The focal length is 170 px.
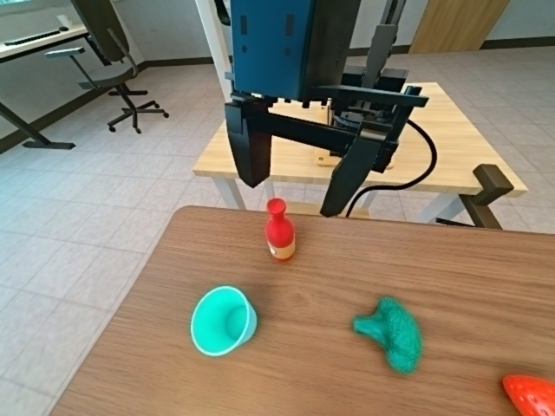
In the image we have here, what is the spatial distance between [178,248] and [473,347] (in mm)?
354

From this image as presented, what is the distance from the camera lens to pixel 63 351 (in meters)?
0.784

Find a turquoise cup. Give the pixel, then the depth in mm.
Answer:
(223, 313), 189 mm

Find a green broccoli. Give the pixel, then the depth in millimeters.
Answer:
(394, 317), 166 millimeters

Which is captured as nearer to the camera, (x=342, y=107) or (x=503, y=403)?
(x=342, y=107)

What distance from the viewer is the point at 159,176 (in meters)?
1.443

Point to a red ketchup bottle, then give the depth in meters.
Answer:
[277, 233], 0.172 meters

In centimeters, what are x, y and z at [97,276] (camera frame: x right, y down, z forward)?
(-101.2, 38.8, 97.6)

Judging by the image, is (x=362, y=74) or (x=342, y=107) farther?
(x=362, y=74)

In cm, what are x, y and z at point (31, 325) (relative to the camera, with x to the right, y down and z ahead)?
(-121.5, 58.1, 85.8)

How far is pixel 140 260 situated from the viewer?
39.87 inches

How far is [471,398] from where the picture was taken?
0.488 feet

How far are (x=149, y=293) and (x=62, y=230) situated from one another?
64.32 inches

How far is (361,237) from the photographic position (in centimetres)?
24.2

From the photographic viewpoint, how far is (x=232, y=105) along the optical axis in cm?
9.6

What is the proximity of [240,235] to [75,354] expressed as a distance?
1.165 metres

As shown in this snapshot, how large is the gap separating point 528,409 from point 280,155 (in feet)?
1.302

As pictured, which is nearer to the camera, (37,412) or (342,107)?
(342,107)

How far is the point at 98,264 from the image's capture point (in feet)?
3.345

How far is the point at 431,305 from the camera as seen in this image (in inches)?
7.46
